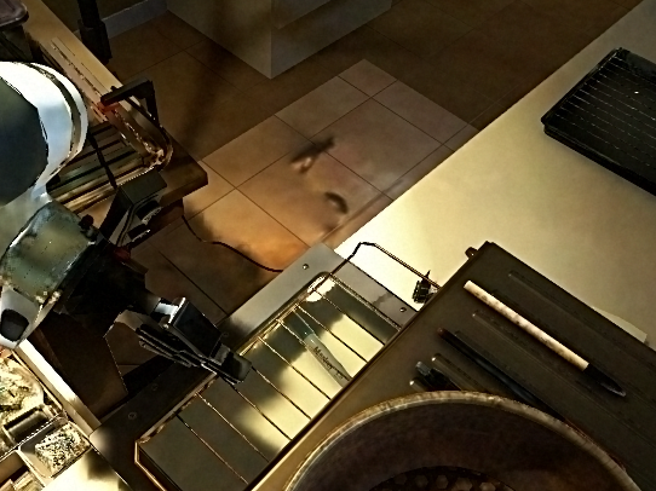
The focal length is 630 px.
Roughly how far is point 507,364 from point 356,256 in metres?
0.393

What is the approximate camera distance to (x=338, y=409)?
46.7cm

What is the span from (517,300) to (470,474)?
17.5cm

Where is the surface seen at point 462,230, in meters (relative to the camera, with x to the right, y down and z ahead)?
(0.194, -0.022, 0.918)

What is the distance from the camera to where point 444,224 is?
3.026ft

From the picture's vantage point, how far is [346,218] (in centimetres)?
213.9

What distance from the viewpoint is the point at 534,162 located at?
1.017 metres

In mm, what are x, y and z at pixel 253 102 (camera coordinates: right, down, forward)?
(-287, -553, 2462)

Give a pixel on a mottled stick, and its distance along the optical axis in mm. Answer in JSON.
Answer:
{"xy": [479, 292], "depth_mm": 533}

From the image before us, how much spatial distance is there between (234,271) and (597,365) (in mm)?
1547

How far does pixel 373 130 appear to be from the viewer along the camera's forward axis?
2.419 meters

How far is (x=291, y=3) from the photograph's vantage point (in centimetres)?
230.5

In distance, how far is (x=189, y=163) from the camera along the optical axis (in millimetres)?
1165

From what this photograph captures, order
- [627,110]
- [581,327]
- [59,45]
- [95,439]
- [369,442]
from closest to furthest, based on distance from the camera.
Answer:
[369,442]
[581,327]
[95,439]
[627,110]
[59,45]

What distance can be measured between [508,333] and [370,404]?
0.134 metres

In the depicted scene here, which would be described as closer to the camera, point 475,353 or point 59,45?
point 475,353

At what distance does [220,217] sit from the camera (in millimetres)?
2097

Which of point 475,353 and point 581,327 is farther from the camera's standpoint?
point 581,327
